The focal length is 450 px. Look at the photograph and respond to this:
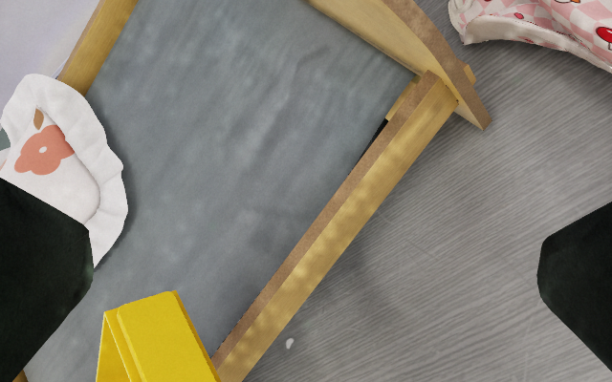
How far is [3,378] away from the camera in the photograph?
0.223ft

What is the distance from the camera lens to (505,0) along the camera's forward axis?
1.119 ft

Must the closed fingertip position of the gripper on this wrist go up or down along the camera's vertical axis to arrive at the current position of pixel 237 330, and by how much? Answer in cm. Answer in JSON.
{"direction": "down", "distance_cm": 9.3}

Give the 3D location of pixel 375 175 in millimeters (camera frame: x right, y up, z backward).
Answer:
(45, 10, -293)

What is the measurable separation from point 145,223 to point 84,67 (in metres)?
0.21

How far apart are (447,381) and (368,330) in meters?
0.07

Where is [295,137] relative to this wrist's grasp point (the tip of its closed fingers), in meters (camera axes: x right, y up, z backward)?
(-0.012, 0.048, -0.257)

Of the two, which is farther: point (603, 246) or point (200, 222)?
point (200, 222)

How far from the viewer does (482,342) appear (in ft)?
1.07

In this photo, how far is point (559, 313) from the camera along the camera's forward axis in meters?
0.09

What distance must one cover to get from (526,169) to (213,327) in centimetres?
26.9

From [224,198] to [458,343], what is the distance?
0.22 m

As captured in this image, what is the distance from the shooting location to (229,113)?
0.39 meters

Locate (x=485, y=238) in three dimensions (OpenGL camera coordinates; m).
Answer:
(0.134, -0.035, -0.336)

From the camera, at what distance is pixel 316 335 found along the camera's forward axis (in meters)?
0.40

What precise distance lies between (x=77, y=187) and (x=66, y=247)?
1.305 feet

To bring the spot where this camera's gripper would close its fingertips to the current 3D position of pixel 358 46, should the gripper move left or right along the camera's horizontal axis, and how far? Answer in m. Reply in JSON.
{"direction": "right", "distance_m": 0.034}

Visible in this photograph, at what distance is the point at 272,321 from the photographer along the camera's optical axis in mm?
330

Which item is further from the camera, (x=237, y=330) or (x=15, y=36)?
(x=15, y=36)

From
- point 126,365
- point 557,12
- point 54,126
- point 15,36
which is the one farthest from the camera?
point 15,36

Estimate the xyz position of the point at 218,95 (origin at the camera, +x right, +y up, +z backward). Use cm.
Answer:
(-7.7, 8.5, -39.7)

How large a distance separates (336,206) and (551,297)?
20.3 centimetres

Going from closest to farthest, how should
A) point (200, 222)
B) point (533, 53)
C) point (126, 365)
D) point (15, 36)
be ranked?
point (126, 365)
point (533, 53)
point (200, 222)
point (15, 36)

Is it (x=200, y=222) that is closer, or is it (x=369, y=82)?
(x=369, y=82)

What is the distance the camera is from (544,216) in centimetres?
31.8

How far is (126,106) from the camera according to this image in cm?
46.5

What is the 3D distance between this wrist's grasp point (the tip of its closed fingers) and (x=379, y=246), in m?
0.30
